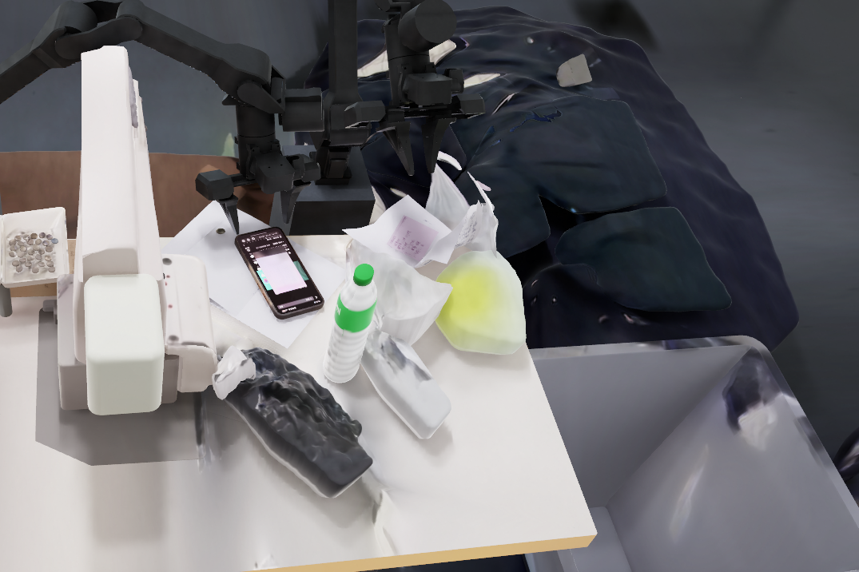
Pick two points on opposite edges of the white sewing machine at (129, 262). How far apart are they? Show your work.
Real size ≈ 51.4 cm
Endpoints: (124, 464), (135, 80)
Size in the image = √((135 − 124)² + (464 − 80)²) = 384 px
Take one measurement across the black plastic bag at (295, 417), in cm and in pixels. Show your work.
Real size ≈ 12.1 cm
Endpoints: (265, 448), (325, 388)
Size in the image = √((325 − 265)² + (448 − 388)²) = 85 px
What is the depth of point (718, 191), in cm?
264.1
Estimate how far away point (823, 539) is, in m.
1.781
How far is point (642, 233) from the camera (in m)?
2.238
